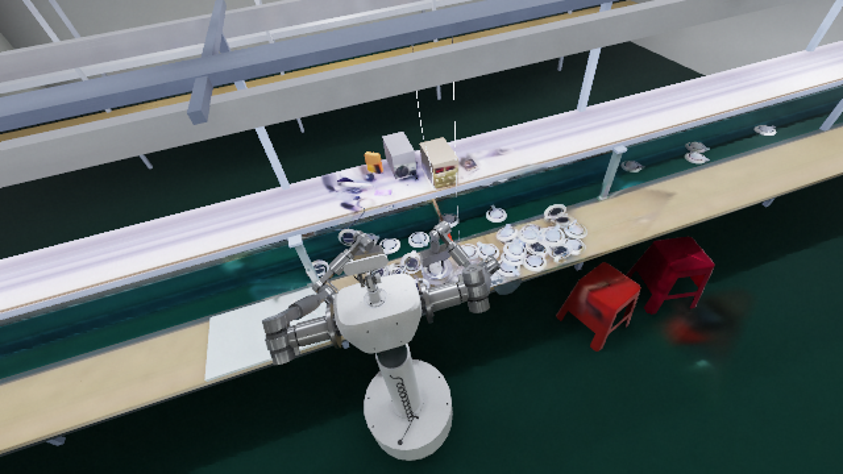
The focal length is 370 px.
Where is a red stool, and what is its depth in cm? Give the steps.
Pixel: (653, 263)
Edge pixels: (645, 251), (696, 302)
Apparent size = sqrt((696 - 645)^2 + (302 - 251)^2) = 72 px
Physical size ≈ 51.0 cm
Depth = focal length * physical size / apparent size = 370 * 51.0 / 72 = 262.1 cm
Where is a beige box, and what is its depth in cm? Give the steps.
Pixel: (444, 161)
Edge pixels: (434, 139), (445, 186)
Apparent size = sqrt((445 - 434)^2 + (186 - 139)^2) = 48 px
Physical size ≈ 26.9 cm
Depth = focal length * physical size / apparent size = 370 * 26.9 / 48 = 207.4 cm
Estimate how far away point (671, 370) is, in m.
2.42
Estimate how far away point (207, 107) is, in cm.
105.0
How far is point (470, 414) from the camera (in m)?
2.34
